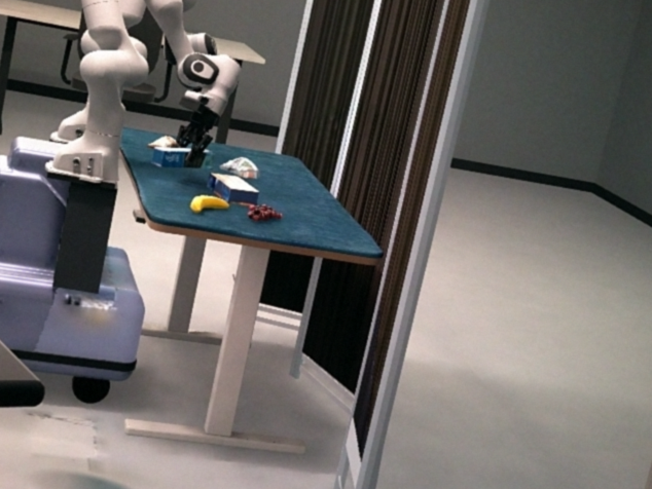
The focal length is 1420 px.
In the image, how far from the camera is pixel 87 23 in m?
4.235

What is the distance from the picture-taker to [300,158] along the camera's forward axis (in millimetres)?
5563

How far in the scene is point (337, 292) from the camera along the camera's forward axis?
5004 mm

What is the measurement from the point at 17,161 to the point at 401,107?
1267mm

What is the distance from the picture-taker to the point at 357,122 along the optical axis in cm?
497.6

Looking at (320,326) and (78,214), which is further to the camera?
(320,326)

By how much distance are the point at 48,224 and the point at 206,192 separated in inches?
19.85

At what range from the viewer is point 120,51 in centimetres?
425.2

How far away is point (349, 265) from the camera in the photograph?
495.2cm

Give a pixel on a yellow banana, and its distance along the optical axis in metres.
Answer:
(196, 204), 4.176 metres

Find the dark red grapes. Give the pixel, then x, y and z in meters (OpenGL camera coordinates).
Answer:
(254, 212), at (-0.214, 0.097, -4.258)

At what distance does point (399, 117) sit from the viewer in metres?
4.742

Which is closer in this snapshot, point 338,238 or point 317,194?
point 338,238

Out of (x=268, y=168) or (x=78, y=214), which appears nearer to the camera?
(x=78, y=214)

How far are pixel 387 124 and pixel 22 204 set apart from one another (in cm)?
124.6

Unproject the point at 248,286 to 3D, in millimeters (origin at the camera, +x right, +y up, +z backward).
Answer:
(-236, -127, -4322)

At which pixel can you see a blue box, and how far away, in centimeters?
(168,160), 429.8 centimeters

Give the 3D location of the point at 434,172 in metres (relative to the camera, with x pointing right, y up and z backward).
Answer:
(0.234, 0.156, -3.065)

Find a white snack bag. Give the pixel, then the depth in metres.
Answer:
(247, 171), 4.881 metres

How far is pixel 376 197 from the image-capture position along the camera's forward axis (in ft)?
15.836

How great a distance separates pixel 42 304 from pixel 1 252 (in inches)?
9.77
